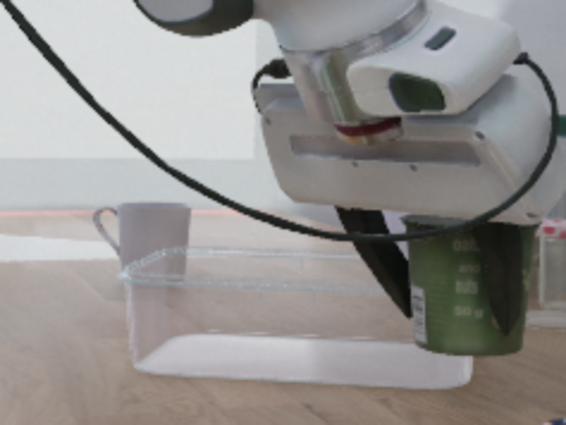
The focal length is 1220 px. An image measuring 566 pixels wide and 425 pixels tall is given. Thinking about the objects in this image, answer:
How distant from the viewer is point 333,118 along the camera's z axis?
0.68 m

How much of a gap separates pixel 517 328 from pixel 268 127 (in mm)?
203

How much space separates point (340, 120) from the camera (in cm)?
68.2

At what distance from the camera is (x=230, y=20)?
2.233 feet

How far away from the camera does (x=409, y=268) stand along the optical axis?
0.80 meters

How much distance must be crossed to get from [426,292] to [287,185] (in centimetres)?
11.3

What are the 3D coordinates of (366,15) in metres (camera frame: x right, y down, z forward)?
(0.045, -0.106, 0.649)

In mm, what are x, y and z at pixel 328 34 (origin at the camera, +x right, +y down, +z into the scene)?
(24, -96, 652)

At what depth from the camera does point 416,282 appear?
78.7 cm

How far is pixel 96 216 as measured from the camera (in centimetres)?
135.3

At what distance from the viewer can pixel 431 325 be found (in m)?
0.78

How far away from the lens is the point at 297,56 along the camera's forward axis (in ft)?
2.20

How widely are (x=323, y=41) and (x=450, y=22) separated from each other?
0.238 feet

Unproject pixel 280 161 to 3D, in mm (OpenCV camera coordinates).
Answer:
(-2, -33, 783)

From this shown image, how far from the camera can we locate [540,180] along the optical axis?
2.174 feet
